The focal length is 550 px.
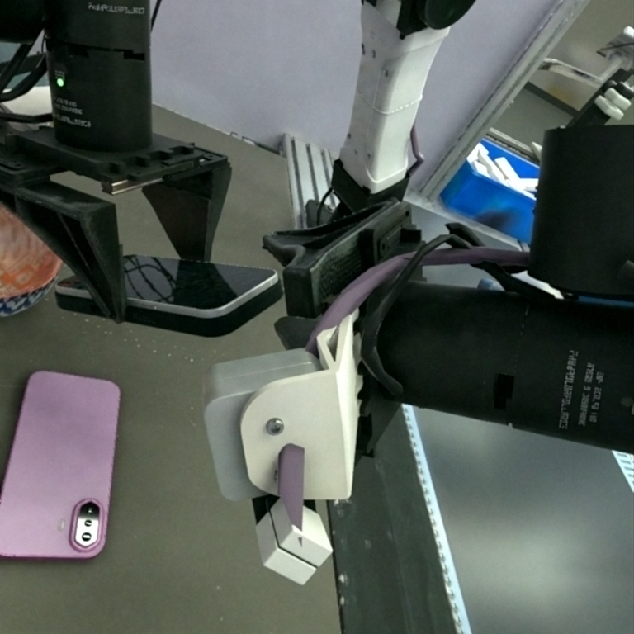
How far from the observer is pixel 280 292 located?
0.353m

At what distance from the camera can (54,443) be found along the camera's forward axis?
410 mm

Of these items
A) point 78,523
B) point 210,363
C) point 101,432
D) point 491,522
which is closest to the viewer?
point 78,523

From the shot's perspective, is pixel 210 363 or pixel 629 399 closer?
pixel 629 399

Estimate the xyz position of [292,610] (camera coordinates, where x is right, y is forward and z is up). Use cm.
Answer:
(-1.9, 42.3, -22.6)

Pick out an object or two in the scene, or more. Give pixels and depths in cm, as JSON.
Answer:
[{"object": "pink phone", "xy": [61, 518], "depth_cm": 37.9}, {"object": "black phone case", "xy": [197, 325], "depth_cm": 31.1}]

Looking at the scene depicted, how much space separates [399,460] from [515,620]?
0.179 m

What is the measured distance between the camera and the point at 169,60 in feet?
2.794

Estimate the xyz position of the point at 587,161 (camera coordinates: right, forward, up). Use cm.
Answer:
(9.0, 18.2, 5.2)

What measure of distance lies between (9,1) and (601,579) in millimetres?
725

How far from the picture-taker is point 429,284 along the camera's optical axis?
0.797 feet

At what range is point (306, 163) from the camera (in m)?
0.920

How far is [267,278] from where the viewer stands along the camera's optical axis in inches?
13.64

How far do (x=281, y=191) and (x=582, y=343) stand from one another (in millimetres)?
675

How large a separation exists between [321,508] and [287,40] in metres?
0.700

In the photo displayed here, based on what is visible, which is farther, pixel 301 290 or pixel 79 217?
pixel 79 217

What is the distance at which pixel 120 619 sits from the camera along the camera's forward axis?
364 millimetres

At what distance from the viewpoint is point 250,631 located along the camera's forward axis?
398 millimetres
